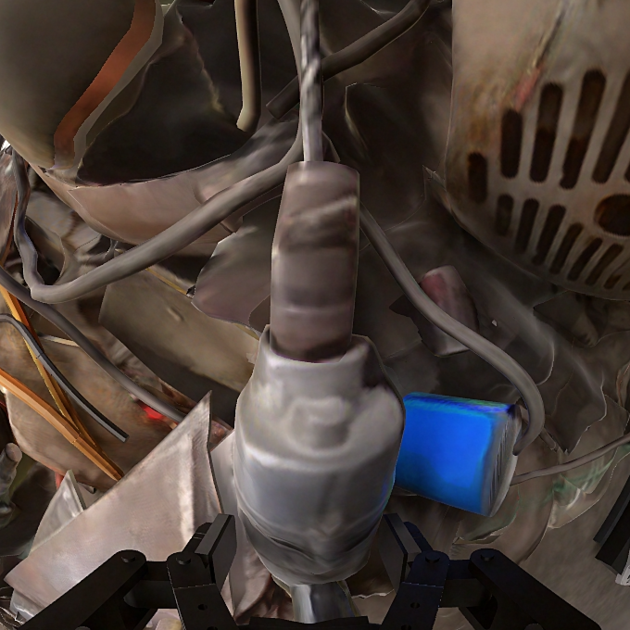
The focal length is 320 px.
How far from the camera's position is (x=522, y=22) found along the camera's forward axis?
0.187 ft

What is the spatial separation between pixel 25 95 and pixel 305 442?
13.4 centimetres

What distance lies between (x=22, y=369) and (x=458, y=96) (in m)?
0.266

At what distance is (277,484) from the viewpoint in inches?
3.19

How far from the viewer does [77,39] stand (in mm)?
48

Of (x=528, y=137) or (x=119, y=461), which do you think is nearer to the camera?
(x=528, y=137)

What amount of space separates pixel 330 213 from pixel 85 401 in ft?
0.478

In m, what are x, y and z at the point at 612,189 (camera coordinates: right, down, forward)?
(0.145, -0.060, 0.098)

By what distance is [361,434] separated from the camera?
0.089 meters

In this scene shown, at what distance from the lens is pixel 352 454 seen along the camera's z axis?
0.085 meters

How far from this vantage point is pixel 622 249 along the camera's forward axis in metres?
0.127

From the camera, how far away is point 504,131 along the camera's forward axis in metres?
0.101

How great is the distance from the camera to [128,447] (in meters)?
0.168

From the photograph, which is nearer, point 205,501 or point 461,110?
point 461,110

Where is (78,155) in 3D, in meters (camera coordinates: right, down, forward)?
(-0.090, -0.061, 0.087)

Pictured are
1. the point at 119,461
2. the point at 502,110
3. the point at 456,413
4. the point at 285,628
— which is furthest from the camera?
the point at 119,461

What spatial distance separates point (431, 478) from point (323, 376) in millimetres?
75
